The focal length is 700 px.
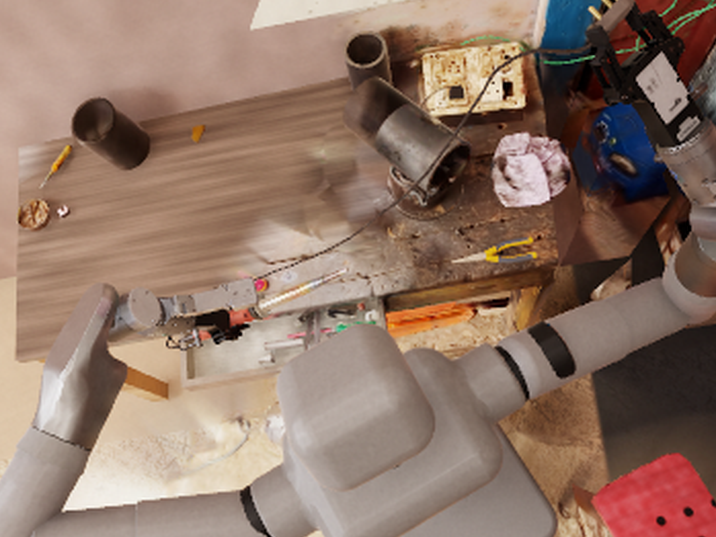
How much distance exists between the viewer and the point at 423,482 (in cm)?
86.6

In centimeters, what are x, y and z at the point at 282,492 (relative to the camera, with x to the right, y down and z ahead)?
(-9.9, 29.1, 90.3)

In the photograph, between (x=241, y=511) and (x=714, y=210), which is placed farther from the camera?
(x=241, y=511)

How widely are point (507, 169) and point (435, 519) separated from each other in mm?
888

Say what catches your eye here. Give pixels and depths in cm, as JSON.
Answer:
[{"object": "pale pink rag", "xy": [530, 156], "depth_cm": 144.1}, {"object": "cylindrical machine housing", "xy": [396, 113], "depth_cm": 125.2}, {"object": "dark open cylinder", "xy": [97, 132], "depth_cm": 154.8}, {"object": "plug", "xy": [622, 7], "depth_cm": 66.3}]

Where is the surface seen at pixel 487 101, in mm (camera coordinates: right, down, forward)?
(266, -345, 1447)

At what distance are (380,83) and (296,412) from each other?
0.774m

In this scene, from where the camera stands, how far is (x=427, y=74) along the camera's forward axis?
58.50 inches

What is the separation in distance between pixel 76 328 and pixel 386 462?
459 mm

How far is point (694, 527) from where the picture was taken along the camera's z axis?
174.1cm

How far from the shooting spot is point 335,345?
77.1 cm

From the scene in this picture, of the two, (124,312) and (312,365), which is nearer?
(312,365)

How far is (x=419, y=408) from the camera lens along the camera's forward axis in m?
0.714

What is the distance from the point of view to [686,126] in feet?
2.373

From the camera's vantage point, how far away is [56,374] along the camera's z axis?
88.4cm

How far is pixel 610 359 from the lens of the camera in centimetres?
97.6

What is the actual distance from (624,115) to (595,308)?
774 mm

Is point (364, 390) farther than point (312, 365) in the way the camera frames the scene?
No
